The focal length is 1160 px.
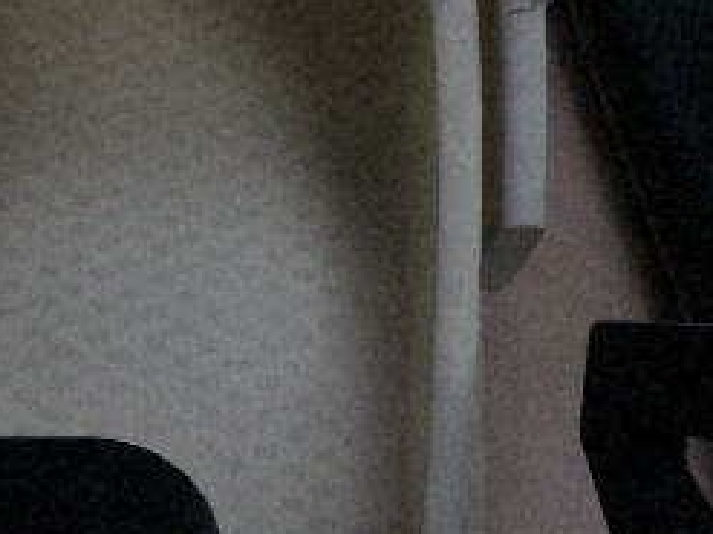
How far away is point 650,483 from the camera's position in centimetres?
12.0

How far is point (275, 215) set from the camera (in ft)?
0.54

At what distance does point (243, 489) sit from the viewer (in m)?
0.15

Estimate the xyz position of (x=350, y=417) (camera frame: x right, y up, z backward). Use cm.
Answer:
(-0.1, -1.9, -15.2)

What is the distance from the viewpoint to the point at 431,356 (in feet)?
0.44

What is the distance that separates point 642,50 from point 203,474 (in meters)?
0.10

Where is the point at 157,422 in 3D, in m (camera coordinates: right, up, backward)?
(-0.026, -0.020, -0.151)

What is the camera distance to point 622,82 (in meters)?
0.19

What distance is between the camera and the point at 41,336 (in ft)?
0.50

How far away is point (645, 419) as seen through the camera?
0.12 meters

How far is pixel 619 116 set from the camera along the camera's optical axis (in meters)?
0.20

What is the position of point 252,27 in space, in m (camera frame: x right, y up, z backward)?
(-0.016, 0.037, -0.177)

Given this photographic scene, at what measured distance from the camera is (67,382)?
151mm
